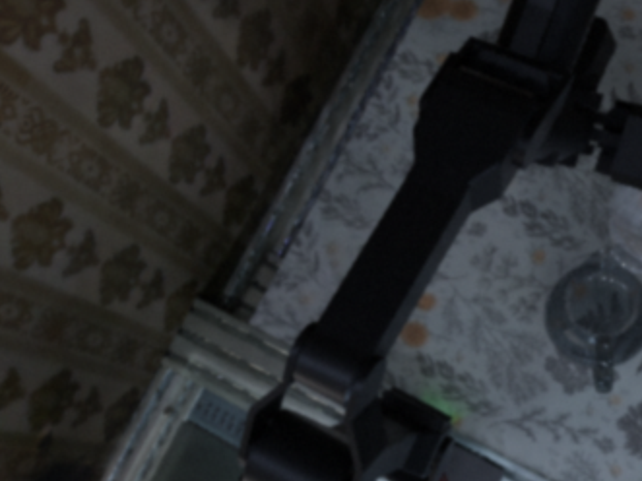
the point at (x=495, y=183)-to-point at (x=340, y=231) depth gap	442 millimetres
the point at (x=113, y=278)-to-point at (x=210, y=352) depth gap	128 millimetres
the point at (x=88, y=160)-to-point at (x=588, y=185) depth gap	158 millimetres
the grey glass carafe located at (x=619, y=315) camera distance	824 millimetres
straight-line distance the point at (x=468, y=326) to the grey glass carafe located at (x=619, y=315)	160 millimetres
the point at (x=588, y=185) → the point at (x=340, y=231) length	285 millimetres
